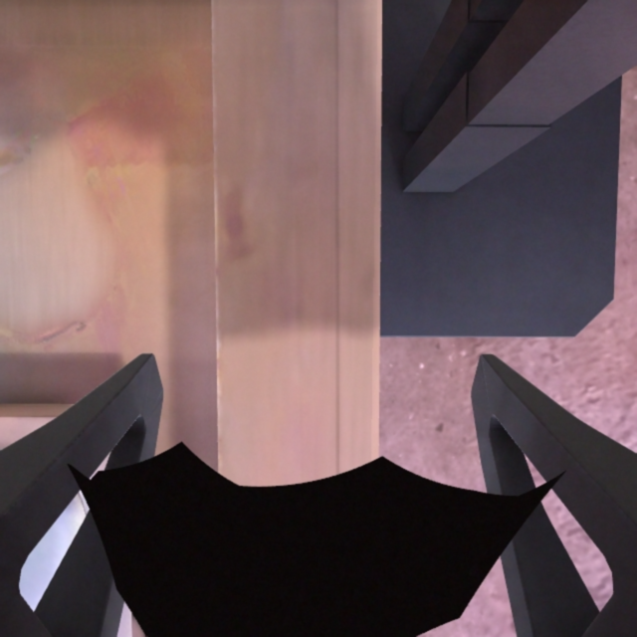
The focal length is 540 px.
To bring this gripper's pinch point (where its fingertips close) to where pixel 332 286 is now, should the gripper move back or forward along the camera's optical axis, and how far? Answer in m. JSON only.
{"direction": "forward", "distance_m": 0.033}

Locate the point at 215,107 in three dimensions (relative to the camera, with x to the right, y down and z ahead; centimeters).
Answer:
(-3.0, -6.2, 15.8)

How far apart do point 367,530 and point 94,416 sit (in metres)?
0.09

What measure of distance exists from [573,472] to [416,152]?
0.71m

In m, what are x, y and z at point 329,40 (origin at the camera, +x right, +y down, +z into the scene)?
(0.003, -0.082, 0.160)

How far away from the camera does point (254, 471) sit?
0.17m

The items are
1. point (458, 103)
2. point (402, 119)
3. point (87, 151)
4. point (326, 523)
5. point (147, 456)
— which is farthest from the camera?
point (402, 119)

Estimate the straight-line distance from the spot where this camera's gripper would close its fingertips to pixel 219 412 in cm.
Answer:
4.6

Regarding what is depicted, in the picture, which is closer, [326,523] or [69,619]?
[326,523]

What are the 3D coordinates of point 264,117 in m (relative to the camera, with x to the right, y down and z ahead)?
(-0.016, -0.059, 0.159)

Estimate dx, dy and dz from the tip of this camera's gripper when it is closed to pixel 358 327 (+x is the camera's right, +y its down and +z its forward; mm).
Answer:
(13, -10, 33)

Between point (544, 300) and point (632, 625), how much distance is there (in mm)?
860

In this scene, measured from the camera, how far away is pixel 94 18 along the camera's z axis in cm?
22.9

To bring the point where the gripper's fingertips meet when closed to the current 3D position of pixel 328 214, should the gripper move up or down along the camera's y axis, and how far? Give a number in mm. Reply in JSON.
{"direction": "up", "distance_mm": 45}

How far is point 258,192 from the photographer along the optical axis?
0.16 metres

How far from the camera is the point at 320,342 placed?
0.17m

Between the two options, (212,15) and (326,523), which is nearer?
(326,523)

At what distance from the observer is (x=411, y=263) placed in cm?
85.8

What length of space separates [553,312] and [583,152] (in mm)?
255

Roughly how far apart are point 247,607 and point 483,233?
89.2 centimetres

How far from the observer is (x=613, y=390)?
1.12 m

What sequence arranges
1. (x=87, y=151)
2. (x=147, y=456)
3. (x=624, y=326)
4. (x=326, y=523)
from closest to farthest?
(x=326, y=523) < (x=147, y=456) < (x=87, y=151) < (x=624, y=326)

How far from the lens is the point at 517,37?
1.252ft

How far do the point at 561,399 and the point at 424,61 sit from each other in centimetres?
75.5

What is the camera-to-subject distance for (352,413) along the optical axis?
0.545 feet

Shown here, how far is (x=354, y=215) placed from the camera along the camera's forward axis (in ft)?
0.53
